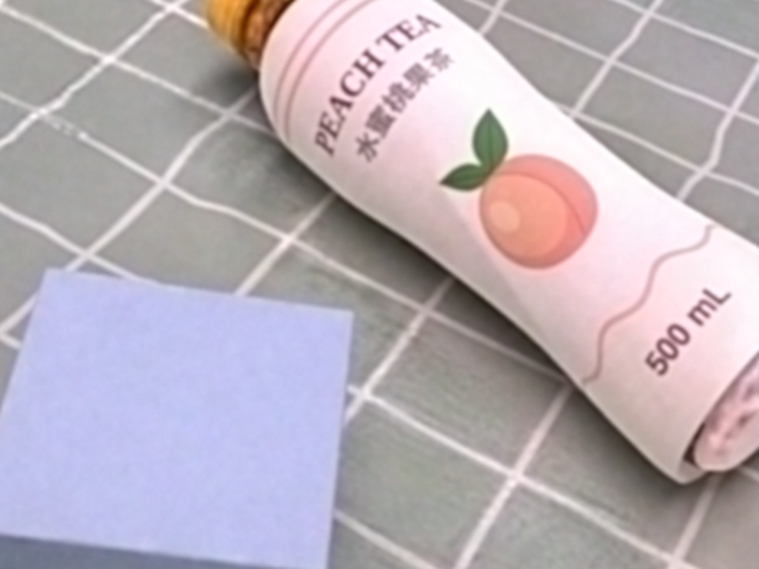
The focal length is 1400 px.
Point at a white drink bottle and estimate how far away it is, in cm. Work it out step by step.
Location: (532, 193)
Opposite edges: (465, 282), (580, 128)
Size in the image = √((580 - 465)² + (282 - 128)²) = 192 px
Real size ≈ 5.4 cm
Distance = focal length · real size / size in the image = 1400 · 5.4 / 192 = 39.4 cm
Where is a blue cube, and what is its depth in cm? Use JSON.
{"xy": [182, 526], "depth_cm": 26.8}
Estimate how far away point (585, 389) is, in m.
0.378
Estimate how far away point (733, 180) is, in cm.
48.2
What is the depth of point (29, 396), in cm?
28.4
